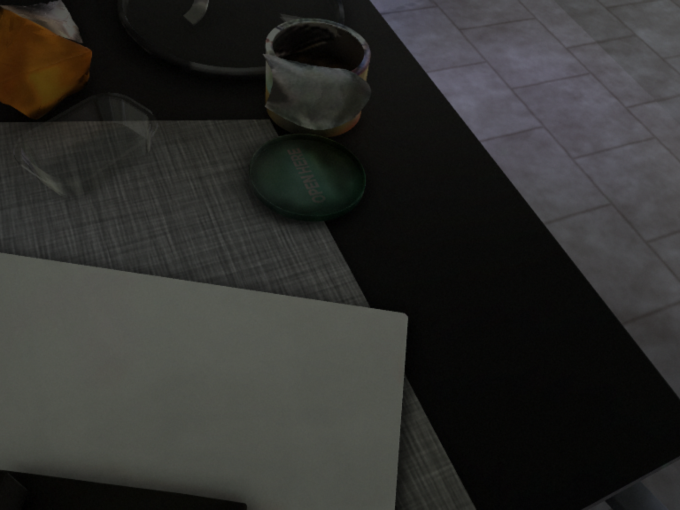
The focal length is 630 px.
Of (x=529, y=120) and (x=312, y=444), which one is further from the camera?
(x=529, y=120)

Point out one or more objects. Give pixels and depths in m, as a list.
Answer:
- clear cup [80,166]: 0.479 m
- green disc [301,187]: 0.487 m

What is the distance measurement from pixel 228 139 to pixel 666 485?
106.8cm

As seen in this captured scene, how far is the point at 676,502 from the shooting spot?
3.654 feet

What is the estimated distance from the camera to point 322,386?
38.4 cm

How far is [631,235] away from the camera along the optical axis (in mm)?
1509

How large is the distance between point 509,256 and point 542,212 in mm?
1128

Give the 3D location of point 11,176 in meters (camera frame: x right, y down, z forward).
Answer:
(-0.237, -0.057, 0.470)

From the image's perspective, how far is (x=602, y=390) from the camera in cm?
40.7

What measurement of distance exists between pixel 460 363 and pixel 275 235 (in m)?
0.160

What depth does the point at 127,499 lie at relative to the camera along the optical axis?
1.047ft

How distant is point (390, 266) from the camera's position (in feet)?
1.490

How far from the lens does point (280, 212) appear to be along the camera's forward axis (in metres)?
0.466

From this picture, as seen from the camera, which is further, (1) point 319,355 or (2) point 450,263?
(2) point 450,263

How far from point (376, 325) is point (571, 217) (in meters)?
1.251

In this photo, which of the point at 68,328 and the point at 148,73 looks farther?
the point at 148,73

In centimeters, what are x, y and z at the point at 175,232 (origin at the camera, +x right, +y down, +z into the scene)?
(-11.6, -1.6, 45.3)

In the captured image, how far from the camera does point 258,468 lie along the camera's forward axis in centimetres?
35.1
